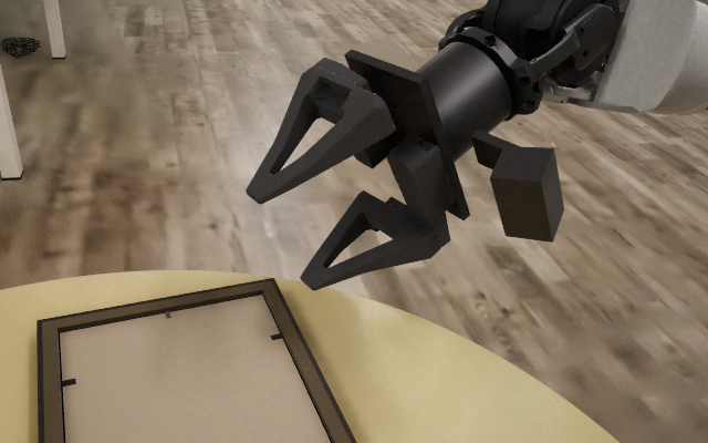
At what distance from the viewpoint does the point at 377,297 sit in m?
1.58

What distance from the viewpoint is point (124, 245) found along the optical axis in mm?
1658

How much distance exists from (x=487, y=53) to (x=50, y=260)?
4.943ft

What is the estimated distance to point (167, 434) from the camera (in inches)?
12.75

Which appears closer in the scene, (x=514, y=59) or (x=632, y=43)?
(x=514, y=59)

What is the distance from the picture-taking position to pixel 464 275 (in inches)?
67.02

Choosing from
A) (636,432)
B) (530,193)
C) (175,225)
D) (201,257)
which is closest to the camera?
(530,193)

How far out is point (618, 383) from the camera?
140.8 centimetres

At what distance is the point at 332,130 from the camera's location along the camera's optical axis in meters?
0.30

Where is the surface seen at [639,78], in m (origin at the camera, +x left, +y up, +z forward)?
(-0.200, 0.100, 0.427)

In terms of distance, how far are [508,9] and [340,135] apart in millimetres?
160

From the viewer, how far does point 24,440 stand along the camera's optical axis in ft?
1.07

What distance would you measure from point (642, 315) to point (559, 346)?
0.31 meters

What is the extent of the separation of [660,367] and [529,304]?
340mm

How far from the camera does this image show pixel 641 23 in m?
0.40

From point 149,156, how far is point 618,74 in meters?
1.90

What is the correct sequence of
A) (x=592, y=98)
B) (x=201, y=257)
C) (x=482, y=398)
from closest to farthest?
1. (x=482, y=398)
2. (x=592, y=98)
3. (x=201, y=257)

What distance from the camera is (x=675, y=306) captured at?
168.2 centimetres

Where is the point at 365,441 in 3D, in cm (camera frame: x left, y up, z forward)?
(-0.7, -12.5, 34.8)

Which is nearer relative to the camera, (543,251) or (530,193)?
(530,193)

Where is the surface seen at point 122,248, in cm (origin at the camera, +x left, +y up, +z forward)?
(62.6, -7.3, 164.5)

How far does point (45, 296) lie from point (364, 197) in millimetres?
231
